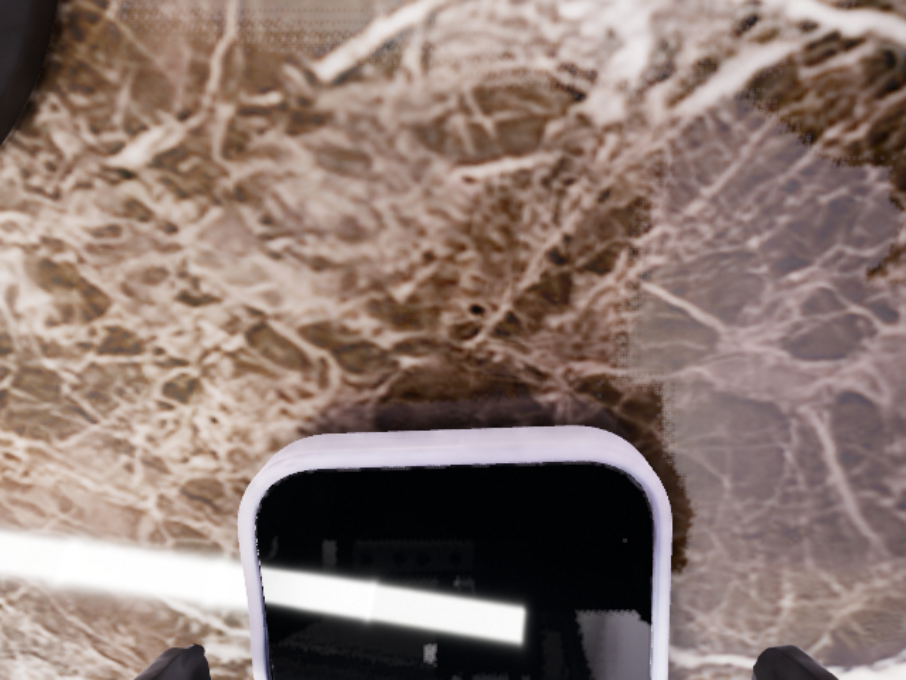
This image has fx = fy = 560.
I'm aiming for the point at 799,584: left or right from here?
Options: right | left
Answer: right
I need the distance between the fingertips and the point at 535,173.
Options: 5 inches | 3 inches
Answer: 3 inches
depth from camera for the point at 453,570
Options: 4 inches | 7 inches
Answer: 4 inches
